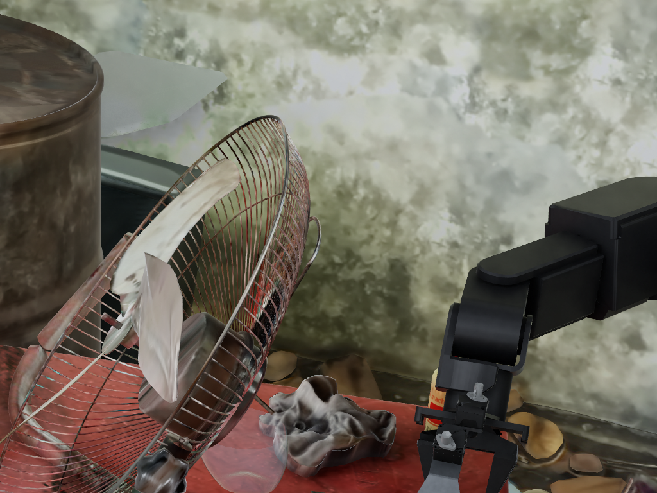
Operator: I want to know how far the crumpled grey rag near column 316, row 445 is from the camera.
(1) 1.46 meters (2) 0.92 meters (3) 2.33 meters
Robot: 3
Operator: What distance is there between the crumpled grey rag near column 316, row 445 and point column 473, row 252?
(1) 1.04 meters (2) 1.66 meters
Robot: 2
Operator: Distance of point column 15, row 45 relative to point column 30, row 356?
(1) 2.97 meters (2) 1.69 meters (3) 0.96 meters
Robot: 3
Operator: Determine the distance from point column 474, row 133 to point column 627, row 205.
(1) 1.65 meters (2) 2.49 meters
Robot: 1
